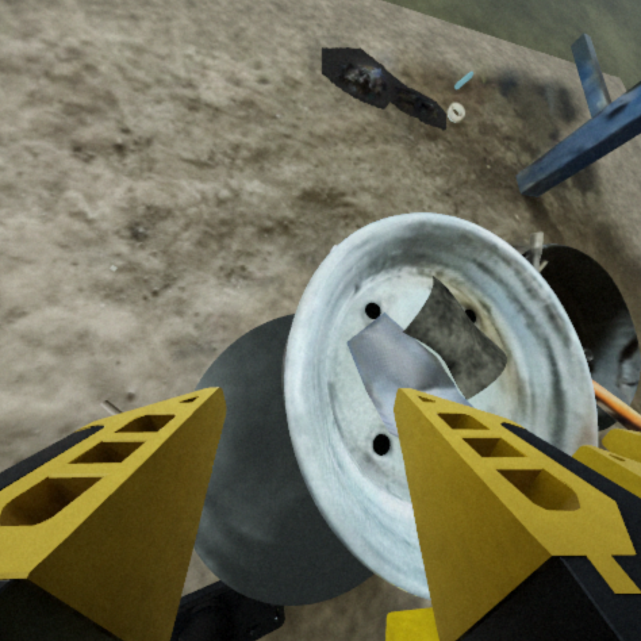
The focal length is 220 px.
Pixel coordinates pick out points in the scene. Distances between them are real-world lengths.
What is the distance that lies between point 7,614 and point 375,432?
0.131 m

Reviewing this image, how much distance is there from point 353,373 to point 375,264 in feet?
0.230

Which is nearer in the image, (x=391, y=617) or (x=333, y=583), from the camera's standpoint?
(x=333, y=583)

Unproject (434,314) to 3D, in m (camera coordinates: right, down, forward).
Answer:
(0.074, -0.004, 0.143)

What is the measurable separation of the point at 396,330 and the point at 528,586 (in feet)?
0.397

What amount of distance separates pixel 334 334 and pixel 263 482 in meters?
0.129

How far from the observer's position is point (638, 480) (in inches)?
3.79

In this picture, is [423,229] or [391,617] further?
[391,617]

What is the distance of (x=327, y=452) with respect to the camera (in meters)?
0.099

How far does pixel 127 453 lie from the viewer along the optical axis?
0.057m

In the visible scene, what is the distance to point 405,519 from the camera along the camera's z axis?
0.369ft

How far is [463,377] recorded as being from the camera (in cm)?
14.7

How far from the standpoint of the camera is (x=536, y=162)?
0.668 meters

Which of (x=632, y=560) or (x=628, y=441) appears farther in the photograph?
(x=628, y=441)

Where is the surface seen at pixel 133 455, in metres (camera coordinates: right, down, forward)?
(-0.041, 0.030, 0.050)

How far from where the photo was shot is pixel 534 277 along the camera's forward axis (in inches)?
5.98

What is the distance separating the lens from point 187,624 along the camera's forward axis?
28.7 cm
